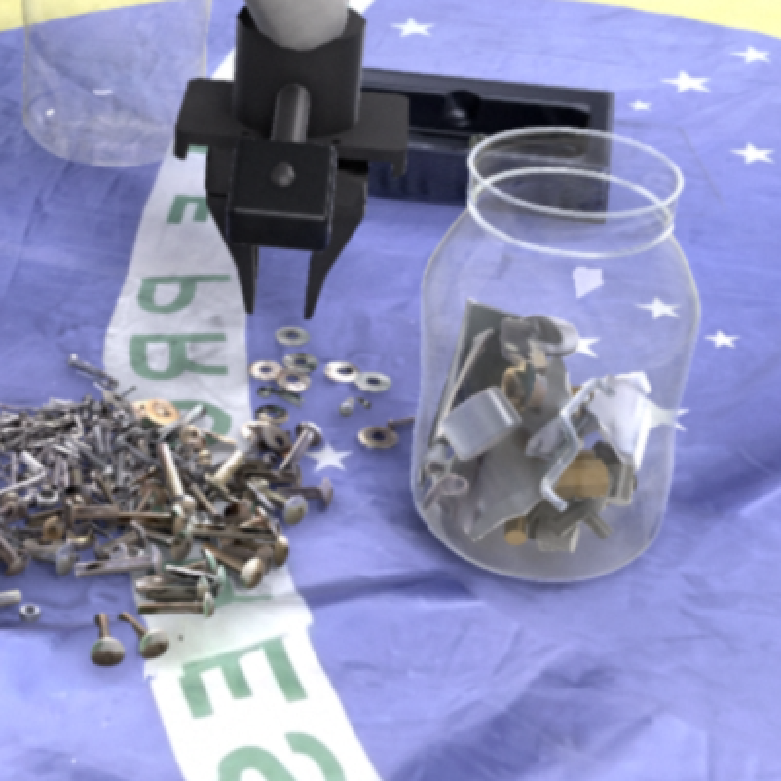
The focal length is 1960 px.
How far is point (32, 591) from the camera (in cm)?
75.0
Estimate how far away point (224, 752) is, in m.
0.671
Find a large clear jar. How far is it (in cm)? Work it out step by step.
Location: (522, 357)
Edge pixels: (545, 582), (570, 126)
Size in pixels = √((570 − 545)² + (582 − 126)²) = 457 px
Physical size ≈ 17.5 cm
Depth = focal length × physical size ÷ size in pixels = 1960 × 17.5 ÷ 457 = 75.1 cm
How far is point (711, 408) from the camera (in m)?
0.882
